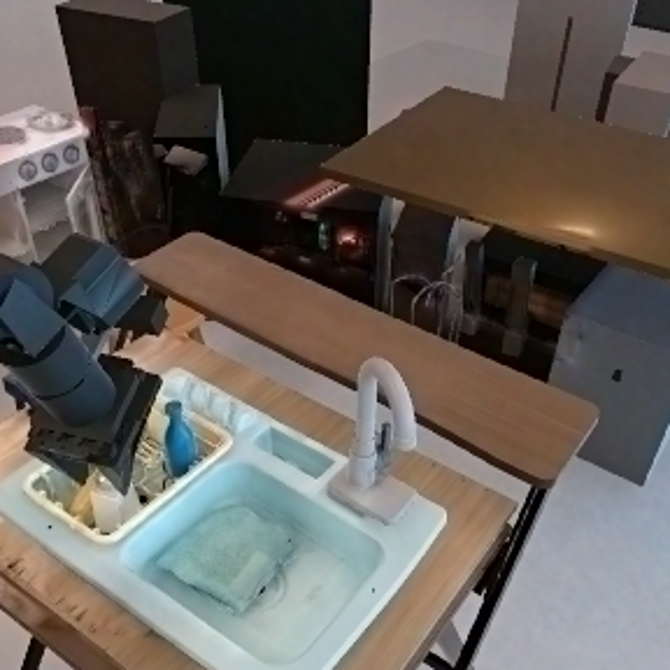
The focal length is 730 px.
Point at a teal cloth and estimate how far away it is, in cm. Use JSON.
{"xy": [238, 552], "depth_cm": 74.6}
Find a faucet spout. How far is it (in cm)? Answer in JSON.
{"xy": [359, 475], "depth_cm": 73.2}
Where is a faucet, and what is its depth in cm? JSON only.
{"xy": [394, 496], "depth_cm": 73.7}
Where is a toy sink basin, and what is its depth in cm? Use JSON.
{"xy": [259, 464], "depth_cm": 77.3}
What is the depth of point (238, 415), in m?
0.803
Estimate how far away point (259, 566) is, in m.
0.735
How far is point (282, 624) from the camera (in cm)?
69.8
